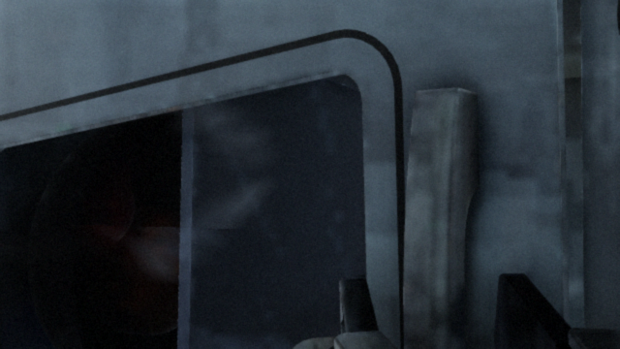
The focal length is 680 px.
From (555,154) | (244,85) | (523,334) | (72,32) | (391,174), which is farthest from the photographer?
(72,32)

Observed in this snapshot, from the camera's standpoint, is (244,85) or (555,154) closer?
(555,154)

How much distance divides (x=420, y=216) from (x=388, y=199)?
0.106 feet

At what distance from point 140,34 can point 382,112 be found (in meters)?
0.100

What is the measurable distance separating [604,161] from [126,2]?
0.562 feet

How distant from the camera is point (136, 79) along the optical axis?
0.248 metres

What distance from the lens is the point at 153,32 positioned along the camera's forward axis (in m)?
0.244

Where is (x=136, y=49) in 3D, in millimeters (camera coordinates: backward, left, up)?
(-248, 63, 45)

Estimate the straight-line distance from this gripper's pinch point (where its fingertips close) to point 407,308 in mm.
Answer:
8

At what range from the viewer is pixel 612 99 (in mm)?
185

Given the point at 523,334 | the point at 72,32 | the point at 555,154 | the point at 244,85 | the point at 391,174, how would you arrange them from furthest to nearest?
1. the point at 72,32
2. the point at 244,85
3. the point at 391,174
4. the point at 555,154
5. the point at 523,334

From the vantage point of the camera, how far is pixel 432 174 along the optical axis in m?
0.169

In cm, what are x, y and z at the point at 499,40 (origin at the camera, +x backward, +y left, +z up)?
(-18.4, -5.1, 3.6)

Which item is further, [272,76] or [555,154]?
[272,76]

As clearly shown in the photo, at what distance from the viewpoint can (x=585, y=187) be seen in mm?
187

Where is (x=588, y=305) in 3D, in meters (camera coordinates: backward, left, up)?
(-0.185, -0.076, -0.036)

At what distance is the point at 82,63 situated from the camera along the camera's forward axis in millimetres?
262

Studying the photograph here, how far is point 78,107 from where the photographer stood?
0.864 feet

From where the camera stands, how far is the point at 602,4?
0.616ft

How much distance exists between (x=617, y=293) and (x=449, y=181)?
59 mm

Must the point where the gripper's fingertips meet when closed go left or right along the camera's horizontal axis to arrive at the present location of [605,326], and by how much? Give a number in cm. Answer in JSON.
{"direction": "right", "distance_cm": 4.9}

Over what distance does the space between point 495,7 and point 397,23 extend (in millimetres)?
28

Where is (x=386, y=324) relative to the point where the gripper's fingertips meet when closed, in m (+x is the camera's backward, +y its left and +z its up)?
(-0.030, 0.008, -0.010)

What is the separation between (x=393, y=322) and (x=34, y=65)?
0.178m

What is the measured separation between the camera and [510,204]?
7.22 inches

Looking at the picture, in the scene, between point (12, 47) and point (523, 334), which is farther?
point (12, 47)

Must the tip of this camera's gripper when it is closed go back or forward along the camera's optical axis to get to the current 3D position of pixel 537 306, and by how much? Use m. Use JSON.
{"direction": "back", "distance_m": 0.024}
